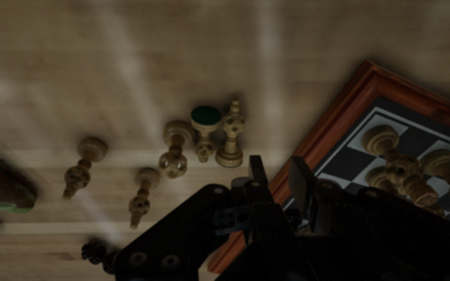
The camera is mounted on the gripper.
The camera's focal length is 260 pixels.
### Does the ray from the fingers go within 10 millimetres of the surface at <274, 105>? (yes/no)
No.

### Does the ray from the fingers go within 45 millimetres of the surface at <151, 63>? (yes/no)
No.

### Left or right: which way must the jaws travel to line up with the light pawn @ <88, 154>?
My answer: left.

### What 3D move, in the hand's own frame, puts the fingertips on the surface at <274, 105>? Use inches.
Using the gripper's own axes, the move from the fingertips to the surface at <274, 105> is 0.6 inches right, 0.8 inches up and 3.4 inches forward.

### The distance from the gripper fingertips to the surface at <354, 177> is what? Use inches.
Looks like 6.1 inches.

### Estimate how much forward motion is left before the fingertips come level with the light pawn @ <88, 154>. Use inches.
3.1 inches ahead.

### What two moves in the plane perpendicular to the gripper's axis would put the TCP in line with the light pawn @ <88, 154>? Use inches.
The gripper should go 6.6 inches left and 1.0 inches down.

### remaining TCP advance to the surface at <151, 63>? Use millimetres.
The surface at <151, 63>: 71 millimetres.

